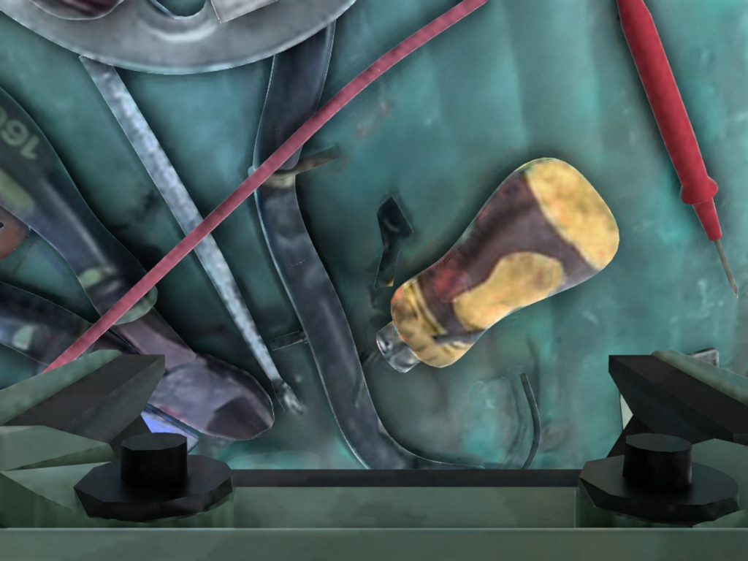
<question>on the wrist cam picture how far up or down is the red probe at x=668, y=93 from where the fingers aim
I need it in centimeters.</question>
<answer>6.6 cm up in the wrist view.</answer>
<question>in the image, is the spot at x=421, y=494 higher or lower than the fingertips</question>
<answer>The spot at x=421, y=494 is lower in the image.</answer>
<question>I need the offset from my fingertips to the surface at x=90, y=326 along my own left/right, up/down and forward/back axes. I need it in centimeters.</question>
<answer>8.1 cm to the left, 0.3 cm up and 7.0 cm forward, relative to the hand.</answer>
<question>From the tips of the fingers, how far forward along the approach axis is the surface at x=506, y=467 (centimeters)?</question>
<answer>11.6 cm ahead.</answer>
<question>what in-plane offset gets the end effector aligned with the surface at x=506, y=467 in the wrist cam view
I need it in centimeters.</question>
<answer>You'd go 4.3 cm to the right and 5.2 cm down.</answer>
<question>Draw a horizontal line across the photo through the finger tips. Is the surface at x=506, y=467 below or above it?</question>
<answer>The surface at x=506, y=467 appears below the finger tips in the photo.</answer>
